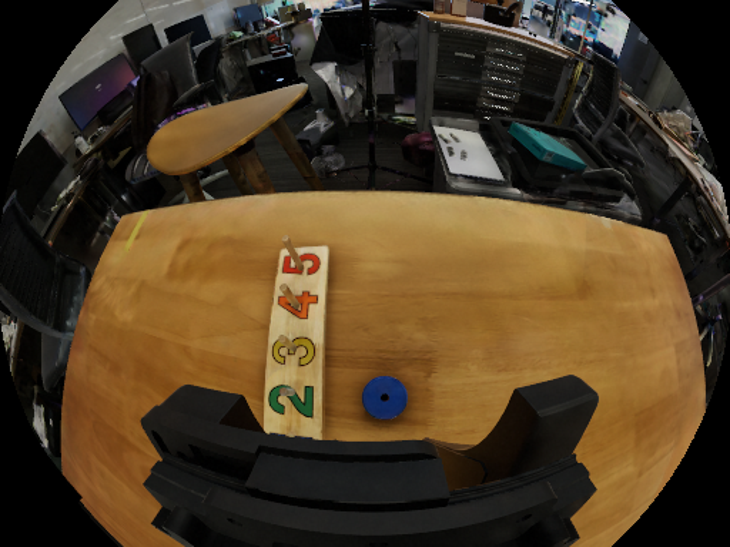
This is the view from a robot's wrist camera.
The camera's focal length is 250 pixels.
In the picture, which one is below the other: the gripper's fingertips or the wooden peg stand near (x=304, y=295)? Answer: the gripper's fingertips
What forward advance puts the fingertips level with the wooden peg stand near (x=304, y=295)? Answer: 12.1cm
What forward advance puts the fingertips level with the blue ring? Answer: 5.6cm
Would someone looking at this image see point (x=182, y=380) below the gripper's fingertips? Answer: no
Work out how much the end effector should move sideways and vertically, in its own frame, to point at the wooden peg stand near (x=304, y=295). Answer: 7.3cm to the left / 6.1cm up
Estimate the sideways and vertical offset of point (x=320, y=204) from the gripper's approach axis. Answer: 7.6cm to the left / 15.5cm up
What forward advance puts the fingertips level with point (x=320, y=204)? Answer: 21.1cm
